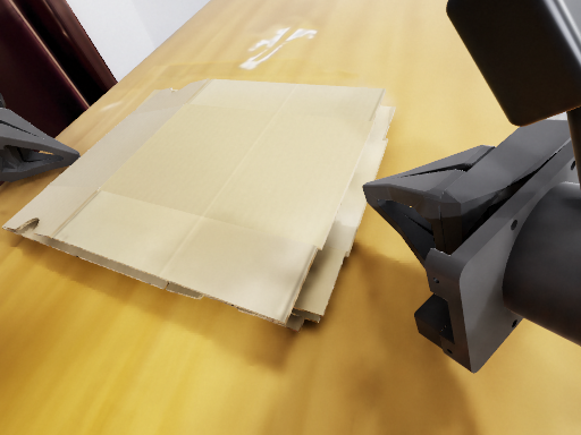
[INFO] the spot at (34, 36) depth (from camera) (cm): 116.9
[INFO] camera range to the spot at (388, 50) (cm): 41.3
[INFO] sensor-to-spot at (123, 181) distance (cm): 26.6
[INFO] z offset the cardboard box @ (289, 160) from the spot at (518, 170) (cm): 11.8
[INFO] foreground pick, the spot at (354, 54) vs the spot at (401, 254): spot at (401, 254)
